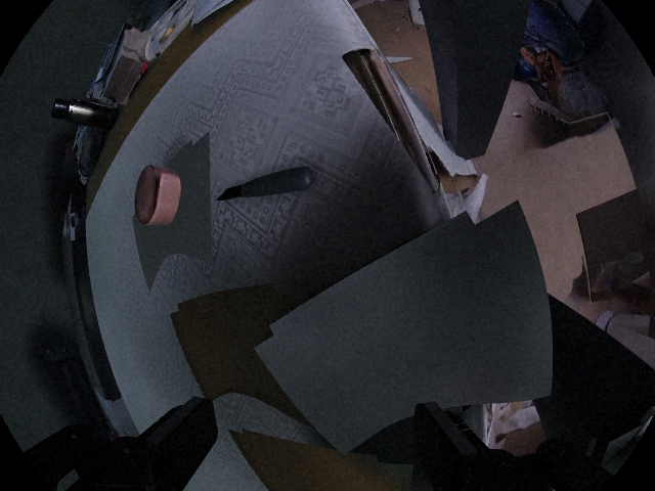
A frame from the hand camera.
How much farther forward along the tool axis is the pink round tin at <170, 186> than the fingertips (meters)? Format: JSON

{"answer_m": 0.195}

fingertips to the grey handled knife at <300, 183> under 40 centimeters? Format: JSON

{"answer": true}

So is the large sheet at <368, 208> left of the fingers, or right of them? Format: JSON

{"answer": "right"}

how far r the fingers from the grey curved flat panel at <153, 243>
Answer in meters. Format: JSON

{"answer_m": 0.408}

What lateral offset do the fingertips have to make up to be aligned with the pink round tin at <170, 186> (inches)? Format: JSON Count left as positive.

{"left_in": 8.2}

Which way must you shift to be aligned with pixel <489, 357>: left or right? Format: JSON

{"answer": "right"}

